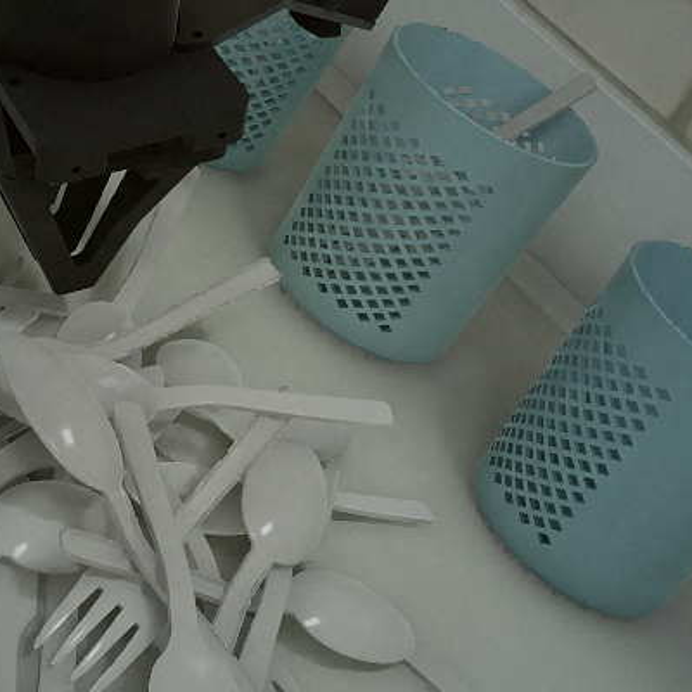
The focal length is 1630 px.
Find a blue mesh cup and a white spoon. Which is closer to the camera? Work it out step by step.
Blue mesh cup: at (416, 294), depth ≈ 62.5 cm
White spoon: at (76, 450), depth ≈ 44.0 cm
Comparison: 44.0 < 62.5
Closer: white spoon
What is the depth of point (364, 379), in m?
0.63
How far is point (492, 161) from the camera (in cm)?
59.0
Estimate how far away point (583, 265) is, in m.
0.76
